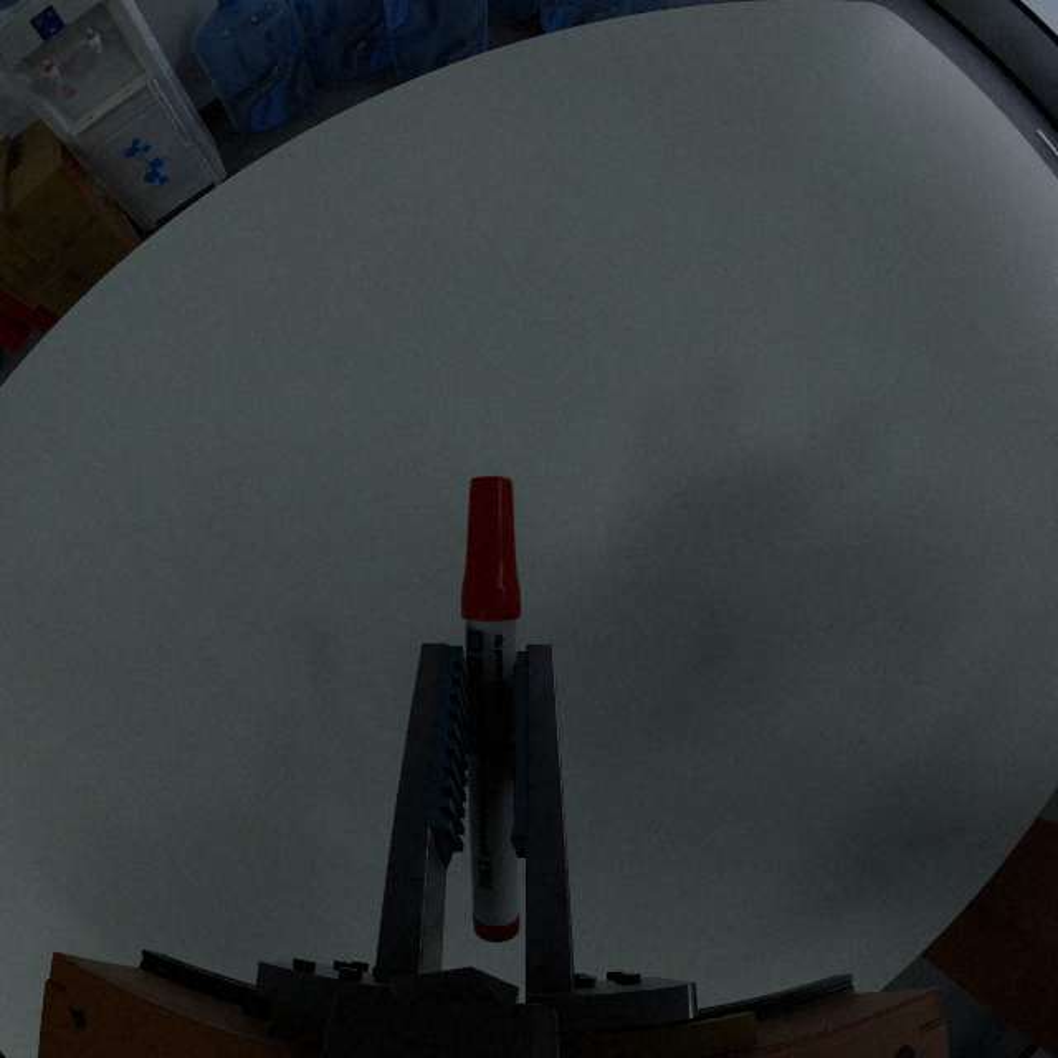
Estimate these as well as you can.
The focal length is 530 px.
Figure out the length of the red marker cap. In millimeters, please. 32
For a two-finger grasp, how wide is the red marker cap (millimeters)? 11
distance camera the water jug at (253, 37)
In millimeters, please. 749
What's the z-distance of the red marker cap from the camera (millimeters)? 116
